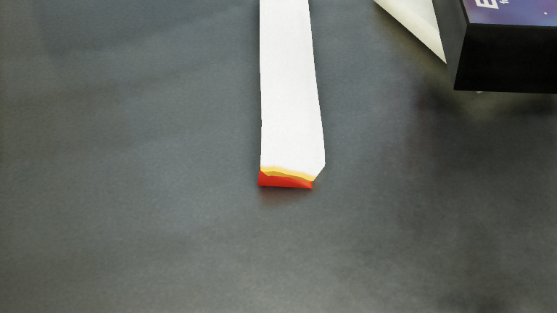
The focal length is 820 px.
Give me the depth of the surface at (389, 19). Round it. -> 37 cm
From where this photo was taken, how far away is the white stick at pixel (279, 30)? Round it. -> 34 cm
How far is the surface at (360, 182) from where the picture was taken? Round it. -> 29 cm
Find the depth of the surface at (371, 162). Round it. -> 30 cm
I'd like the distance from the camera to the surface at (3, 90). Round it. -> 32 cm
